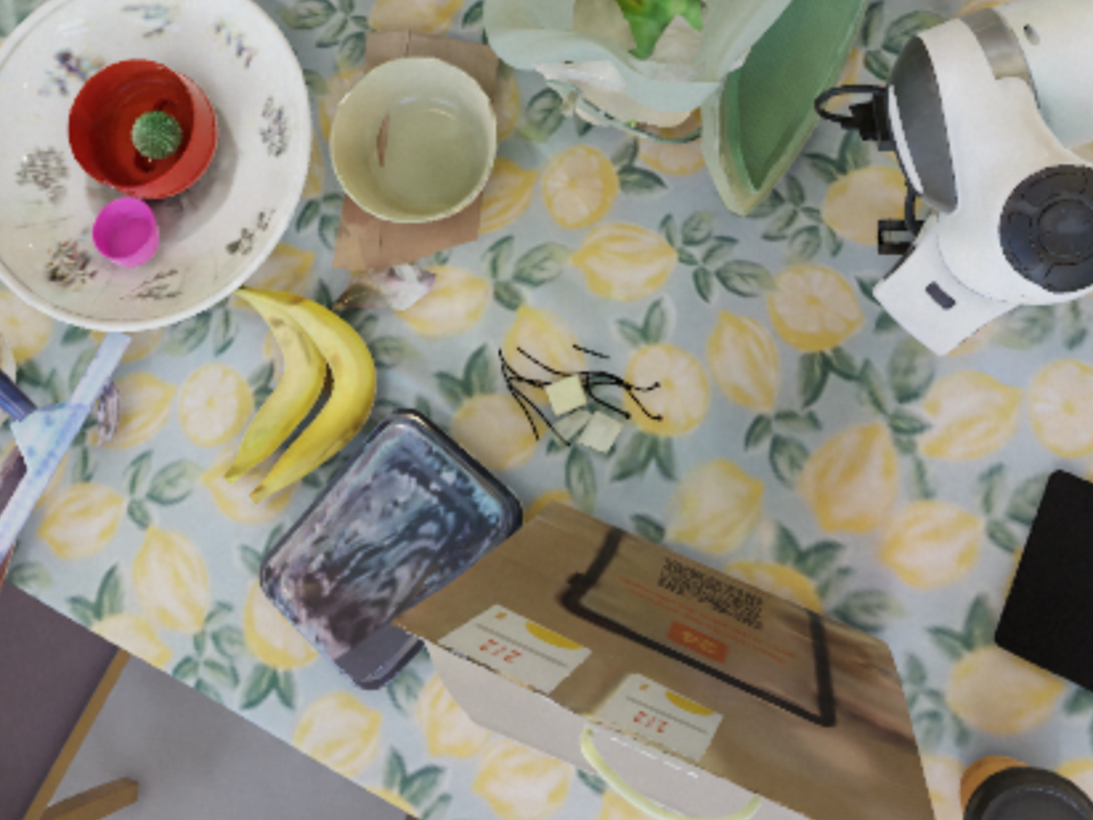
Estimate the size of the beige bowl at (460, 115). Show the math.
True size ≈ 14.7 cm
Opposite edges: (328, 139), (498, 139)
Apparent size = 498 − 328 = 170 px
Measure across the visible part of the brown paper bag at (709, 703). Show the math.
True size ≈ 30.7 cm
Opposite edges: (443, 589), (930, 798)
Apparent size = √((930 − 443)² + (798 − 589)²) = 530 px
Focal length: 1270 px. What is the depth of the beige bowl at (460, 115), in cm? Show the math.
Distance = focal length × true size / apparent size = 1270 × 14.7 / 170 = 109.8 cm
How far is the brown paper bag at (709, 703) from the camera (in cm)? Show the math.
Distance = focal length × true size / apparent size = 1270 × 30.7 / 530 = 73.6 cm
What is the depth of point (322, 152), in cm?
116.8
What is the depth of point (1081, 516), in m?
0.998
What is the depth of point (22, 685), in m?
1.449
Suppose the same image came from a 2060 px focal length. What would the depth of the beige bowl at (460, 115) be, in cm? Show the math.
Distance = focal length × true size / apparent size = 2060 × 14.7 / 170 = 178.1 cm
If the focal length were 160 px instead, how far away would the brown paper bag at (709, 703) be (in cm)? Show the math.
Distance = focal length × true size / apparent size = 160 × 30.7 / 530 = 9.3 cm
